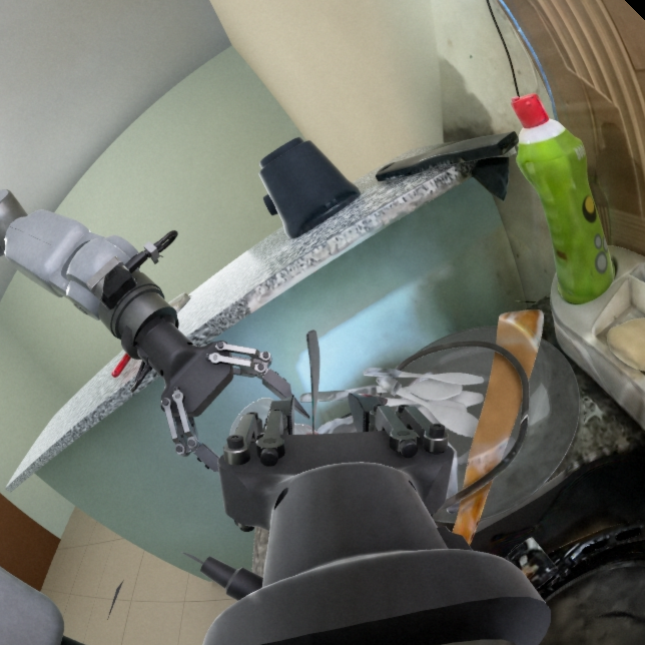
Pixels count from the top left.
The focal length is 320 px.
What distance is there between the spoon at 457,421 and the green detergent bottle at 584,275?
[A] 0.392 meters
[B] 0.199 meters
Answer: [B]
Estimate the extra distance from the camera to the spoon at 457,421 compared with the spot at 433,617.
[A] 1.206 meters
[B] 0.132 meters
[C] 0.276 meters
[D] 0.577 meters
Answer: [C]
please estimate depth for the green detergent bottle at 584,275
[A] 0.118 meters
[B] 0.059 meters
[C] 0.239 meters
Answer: [C]
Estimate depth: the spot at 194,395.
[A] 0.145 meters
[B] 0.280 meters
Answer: [B]
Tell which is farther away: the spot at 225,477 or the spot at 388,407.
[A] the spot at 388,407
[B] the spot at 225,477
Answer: [A]
